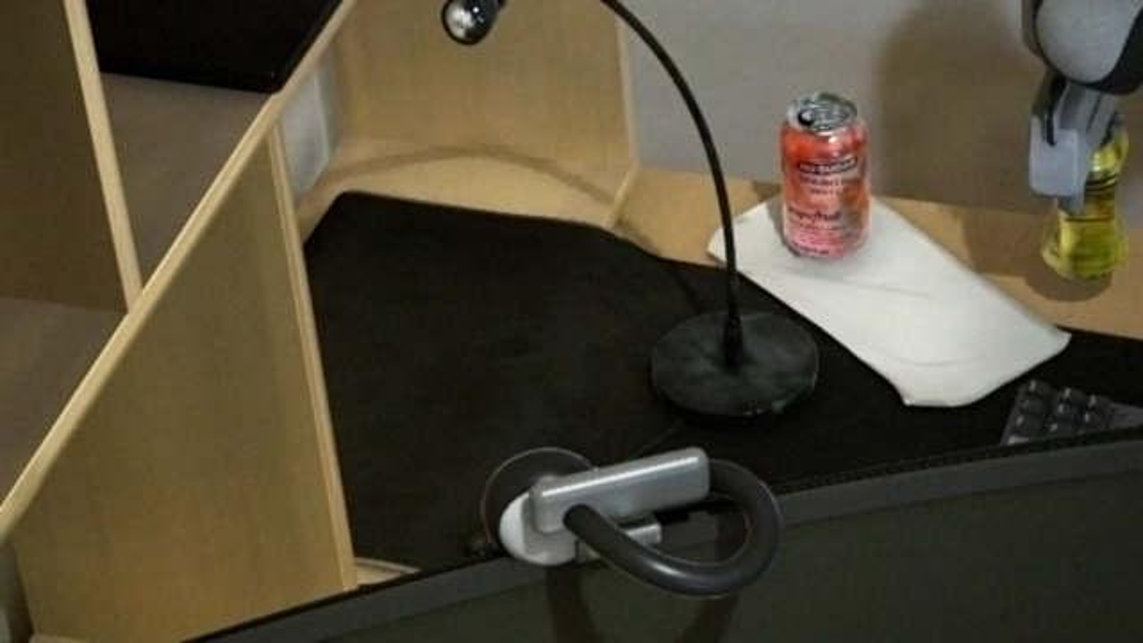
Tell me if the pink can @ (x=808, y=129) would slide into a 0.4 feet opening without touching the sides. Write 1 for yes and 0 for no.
1

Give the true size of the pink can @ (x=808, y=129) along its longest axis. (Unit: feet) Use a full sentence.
The span of the pink can @ (x=808, y=129) along its longest direction is 0.4 feet.

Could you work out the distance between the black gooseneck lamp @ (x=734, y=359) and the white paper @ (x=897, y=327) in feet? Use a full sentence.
The distance separating the black gooseneck lamp @ (x=734, y=359) and the white paper @ (x=897, y=327) is roughly 0.4 feet.

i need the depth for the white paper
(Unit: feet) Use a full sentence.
Seen from the camera, the white paper lies at a depth of 9.0 feet.

